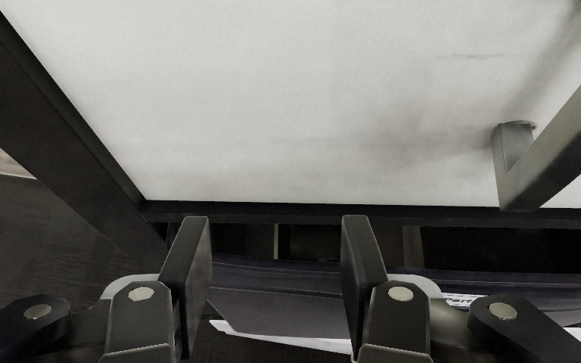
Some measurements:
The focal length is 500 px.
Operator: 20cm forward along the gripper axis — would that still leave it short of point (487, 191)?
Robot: no
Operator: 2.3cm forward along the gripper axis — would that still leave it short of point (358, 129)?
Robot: yes
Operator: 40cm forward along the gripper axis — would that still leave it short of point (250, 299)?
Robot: no
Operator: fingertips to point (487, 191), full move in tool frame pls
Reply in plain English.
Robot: Move the gripper 10.0cm right, 2.2cm down and 9.4cm forward.
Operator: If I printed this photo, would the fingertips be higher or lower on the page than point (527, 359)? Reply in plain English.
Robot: The fingertips are higher in the photo.
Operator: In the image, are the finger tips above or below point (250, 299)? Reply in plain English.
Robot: In the image, the finger tips are above point (250, 299).
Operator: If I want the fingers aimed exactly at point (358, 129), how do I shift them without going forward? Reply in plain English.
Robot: Roughly 3.1cm right and 2.0cm up.
